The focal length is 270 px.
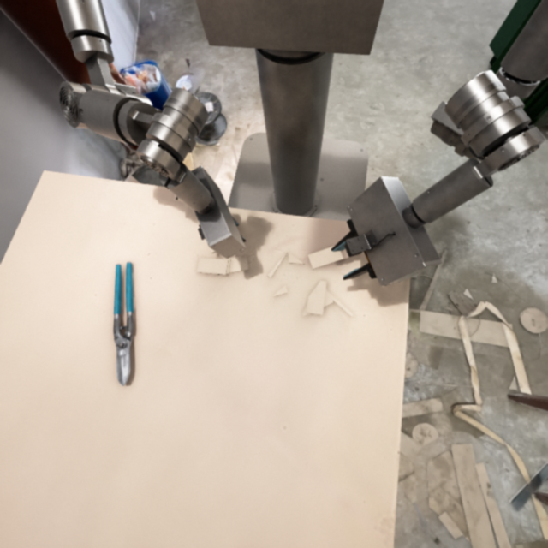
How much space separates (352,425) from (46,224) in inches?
34.61

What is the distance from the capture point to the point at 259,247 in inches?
25.62

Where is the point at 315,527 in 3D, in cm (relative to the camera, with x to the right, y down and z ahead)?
(7.4, 44.9, 48.6)

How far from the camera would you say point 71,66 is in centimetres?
112.5

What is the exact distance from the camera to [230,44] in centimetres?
47.6

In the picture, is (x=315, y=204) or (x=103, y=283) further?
(x=315, y=204)

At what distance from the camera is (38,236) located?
0.713 meters

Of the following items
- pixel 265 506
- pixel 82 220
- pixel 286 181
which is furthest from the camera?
pixel 286 181

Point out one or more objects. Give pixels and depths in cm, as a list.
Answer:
- off-white flat scrap (315, 306): 58.8 cm
- curled beige strip (466, 340): 129.1 cm
- wide beige strip (441, 325): 132.4 cm
- scrap strip (473, 514): 111.9 cm
- off-white rectangular board (211, 263): 64.5 cm
- metal flat bar (520, 499): 110.8 cm

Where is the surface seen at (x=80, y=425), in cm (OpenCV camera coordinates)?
(-41.1, 32.2, 58.0)

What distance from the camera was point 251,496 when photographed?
513mm

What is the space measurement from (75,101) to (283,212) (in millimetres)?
725

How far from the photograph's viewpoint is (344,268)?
0.609 m

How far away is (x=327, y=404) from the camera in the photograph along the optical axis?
0.538 m

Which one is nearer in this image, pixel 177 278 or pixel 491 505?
pixel 177 278

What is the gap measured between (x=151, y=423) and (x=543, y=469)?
156.3cm

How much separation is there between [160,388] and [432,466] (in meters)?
1.240

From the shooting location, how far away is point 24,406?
0.600 metres
